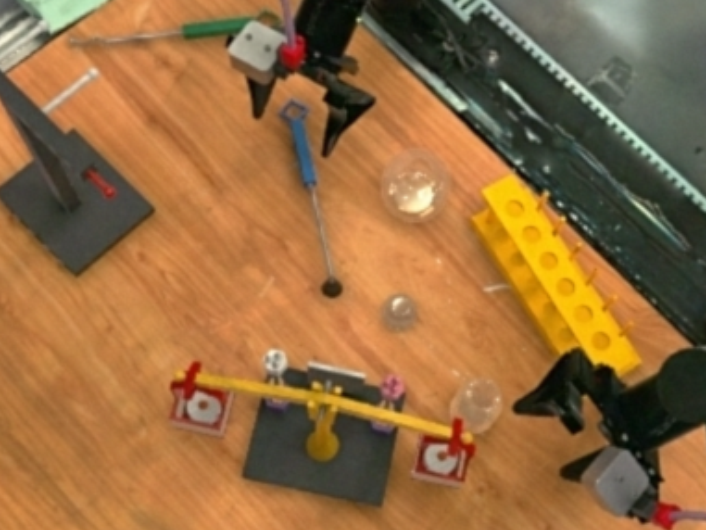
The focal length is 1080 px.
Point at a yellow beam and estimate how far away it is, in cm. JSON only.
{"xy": [330, 401], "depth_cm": 88.7}
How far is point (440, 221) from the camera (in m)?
1.200
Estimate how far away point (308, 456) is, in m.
1.095
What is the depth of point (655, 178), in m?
1.239
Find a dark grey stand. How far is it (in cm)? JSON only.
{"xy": [56, 191], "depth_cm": 110.1}
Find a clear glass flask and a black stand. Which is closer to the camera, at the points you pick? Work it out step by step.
Clear glass flask: pixel (421, 171), depth ≈ 120.8 cm
Black stand: pixel (299, 447), depth ≈ 109.6 cm
Depths: 109.6 < 120.8
Closer: black stand
